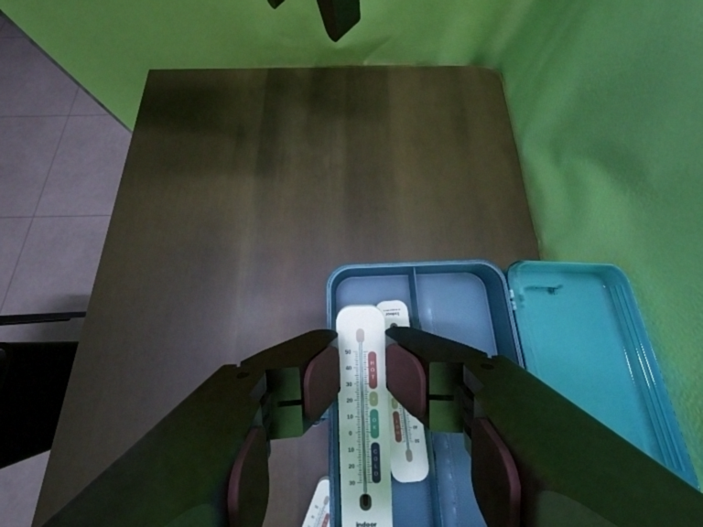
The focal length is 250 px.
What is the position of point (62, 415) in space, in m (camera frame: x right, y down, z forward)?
(-0.359, 0.190, 0.313)

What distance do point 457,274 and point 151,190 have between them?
0.463 m

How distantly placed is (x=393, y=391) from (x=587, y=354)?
0.802 feet

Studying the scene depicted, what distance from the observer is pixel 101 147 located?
1.305 meters

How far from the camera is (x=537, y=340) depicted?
241 mm

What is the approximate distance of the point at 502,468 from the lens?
65 millimetres

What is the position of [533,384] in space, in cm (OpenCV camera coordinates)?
(6.4, 4.3, 8.9)

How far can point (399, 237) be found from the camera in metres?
0.374

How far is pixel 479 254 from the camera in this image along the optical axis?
1.201ft

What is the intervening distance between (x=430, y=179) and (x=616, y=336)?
0.294m

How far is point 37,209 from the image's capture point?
1211mm

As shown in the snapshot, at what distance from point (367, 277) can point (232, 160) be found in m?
0.322

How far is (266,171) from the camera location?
405mm

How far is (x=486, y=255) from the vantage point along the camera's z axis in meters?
0.366

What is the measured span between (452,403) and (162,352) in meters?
0.372

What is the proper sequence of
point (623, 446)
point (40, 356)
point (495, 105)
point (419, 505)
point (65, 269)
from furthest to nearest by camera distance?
point (65, 269) > point (495, 105) > point (40, 356) > point (419, 505) > point (623, 446)

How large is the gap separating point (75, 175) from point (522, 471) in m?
1.929

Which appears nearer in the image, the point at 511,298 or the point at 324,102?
the point at 511,298

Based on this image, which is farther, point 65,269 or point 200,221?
point 65,269

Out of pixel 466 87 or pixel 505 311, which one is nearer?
pixel 505 311

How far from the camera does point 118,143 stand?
1312 mm

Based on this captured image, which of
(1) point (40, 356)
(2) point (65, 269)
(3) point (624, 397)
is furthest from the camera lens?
(2) point (65, 269)

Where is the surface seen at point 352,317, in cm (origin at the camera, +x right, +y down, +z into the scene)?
(0.1, 3.3, 15.7)
